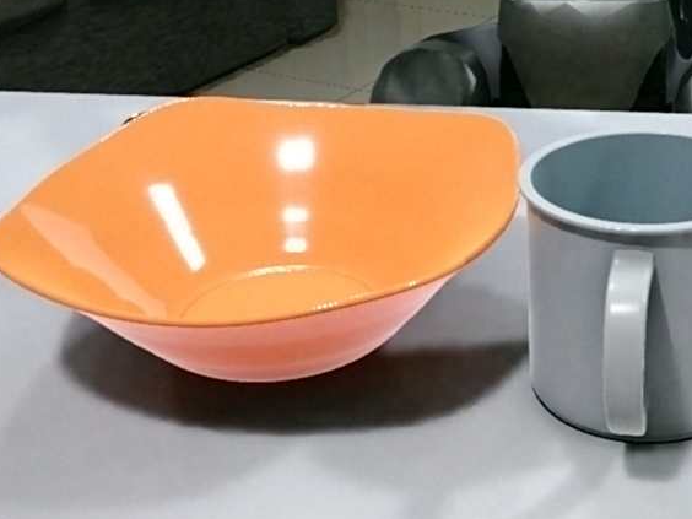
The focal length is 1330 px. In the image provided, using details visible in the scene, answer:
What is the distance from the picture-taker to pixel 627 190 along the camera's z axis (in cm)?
49.7

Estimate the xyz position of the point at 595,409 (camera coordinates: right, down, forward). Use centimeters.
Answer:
(8.5, 5.1, 45.4)

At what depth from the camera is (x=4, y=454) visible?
1.588ft

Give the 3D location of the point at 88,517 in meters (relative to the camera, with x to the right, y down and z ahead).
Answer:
(-0.083, 0.083, 0.448)

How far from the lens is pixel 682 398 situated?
1.459ft

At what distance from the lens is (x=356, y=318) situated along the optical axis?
44.7 cm

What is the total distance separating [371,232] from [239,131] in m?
0.079

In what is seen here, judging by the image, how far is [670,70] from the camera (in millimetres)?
1000

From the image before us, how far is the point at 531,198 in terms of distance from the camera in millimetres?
441

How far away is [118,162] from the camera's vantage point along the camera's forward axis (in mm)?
577

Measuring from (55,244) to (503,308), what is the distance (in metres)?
0.179

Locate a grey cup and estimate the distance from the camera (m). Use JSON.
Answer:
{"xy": [630, 281], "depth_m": 0.407}

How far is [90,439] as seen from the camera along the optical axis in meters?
0.487

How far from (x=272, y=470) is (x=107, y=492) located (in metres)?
0.055

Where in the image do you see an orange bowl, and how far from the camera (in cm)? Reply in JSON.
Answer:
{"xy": [371, 192], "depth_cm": 58.1}

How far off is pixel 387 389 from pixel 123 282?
11.9 cm
